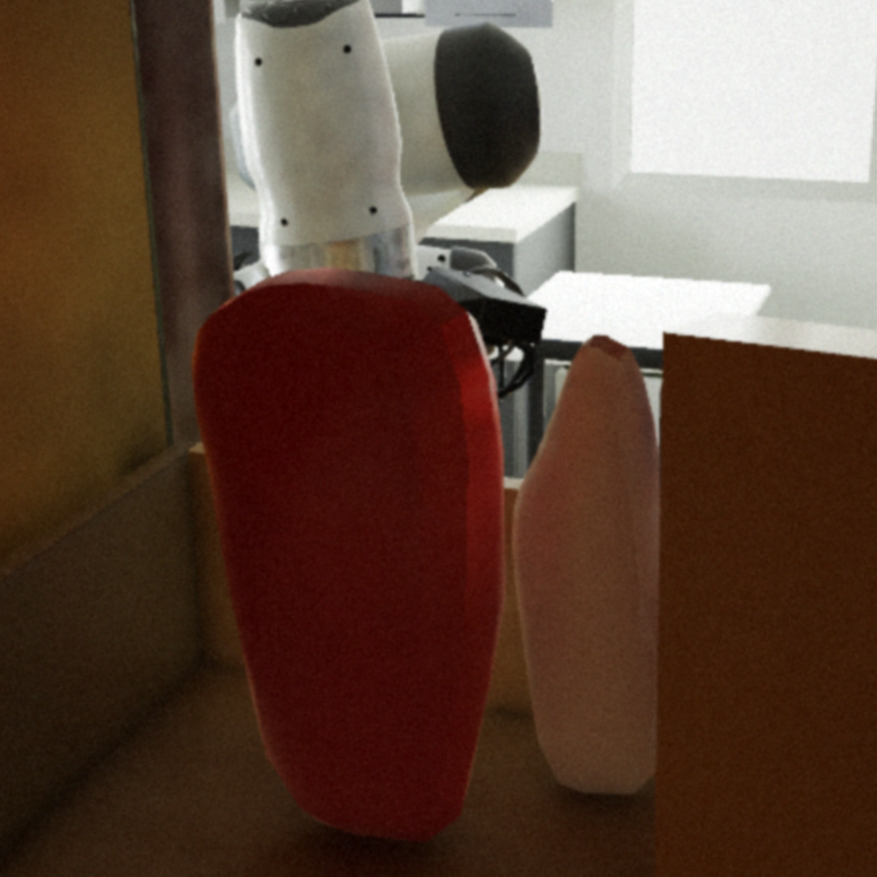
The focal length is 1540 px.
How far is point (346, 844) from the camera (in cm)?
48.9
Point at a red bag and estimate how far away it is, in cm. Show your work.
Pixel: (340, 387)
Edges: (225, 570), (503, 539)
Size in the image = √((503 - 225)² + (570 - 539)²) = 280 px
Real size ≈ 8.1 cm
Depth = focal length × real size / size in the image = 1540 × 8.1 / 280 = 44.5 cm
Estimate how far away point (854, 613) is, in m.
0.336
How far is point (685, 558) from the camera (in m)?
0.345
